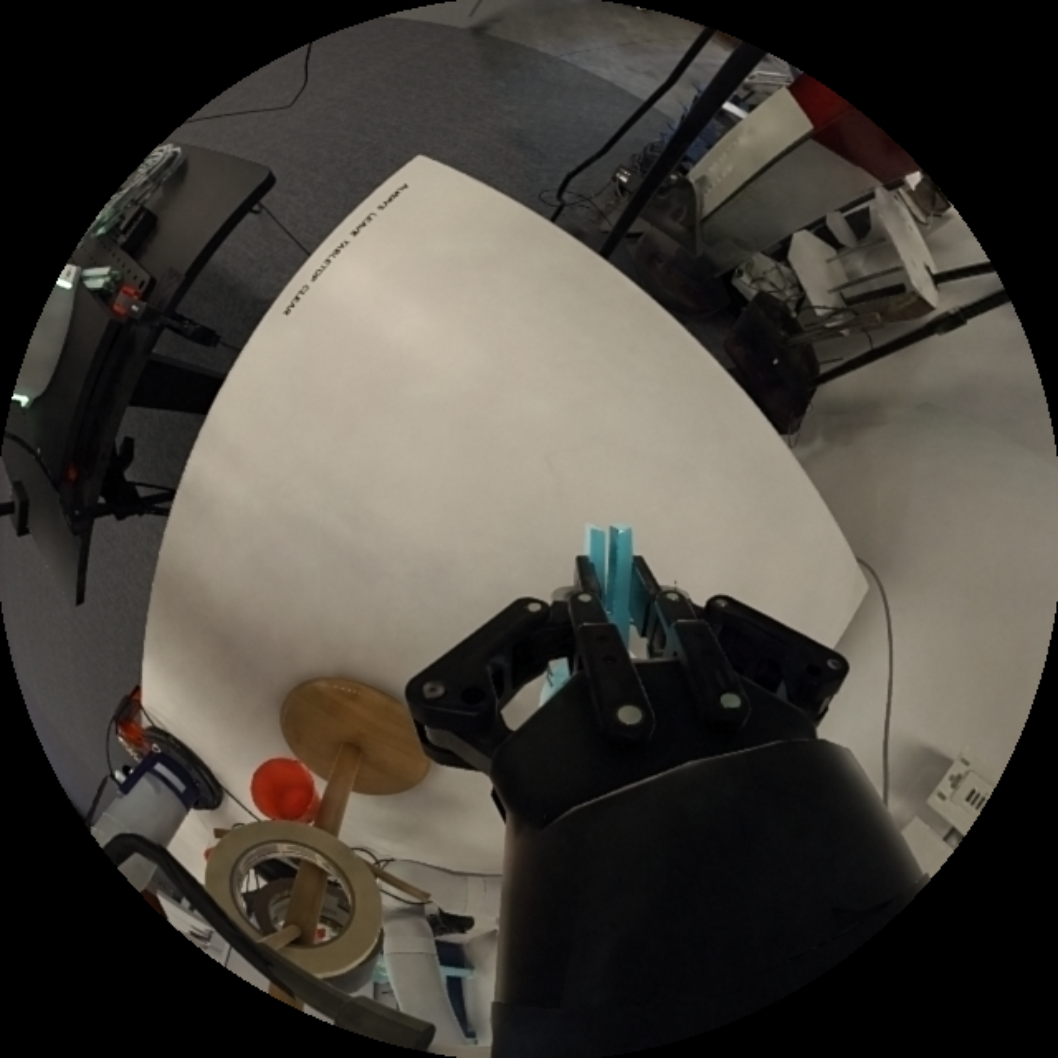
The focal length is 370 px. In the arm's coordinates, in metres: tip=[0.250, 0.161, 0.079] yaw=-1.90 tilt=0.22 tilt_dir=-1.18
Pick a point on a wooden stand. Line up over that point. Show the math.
Wooden stand: pixel (364, 744)
Spot straight below the gripper: (554, 526)
Error right in the picture ≈ -0.183 m
Error up in the picture ≈ -0.207 m
Picture right, in the arm's axes = (cos(yaw), sin(yaw)) = (cos(-1.90), sin(-1.90)) = (-0.323, -0.946)
Picture up, in the arm's axes = (-sin(yaw), cos(yaw)) = (0.946, -0.323)
Move = error right × picture right + error up × picture up = -0.183 × (-0.323, -0.946) + (-0.207) × (0.946, -0.323) = (-0.137, 0.240) m
New position = tip + move = (0.250, 0.161) + (-0.137, 0.240) = (0.113, 0.401) m
Length of the move = √((-0.137)² + 0.240²) = 0.276 m
Lined up to begin with (within 0.02 m)? 0.276 ≥ 0.02, so no
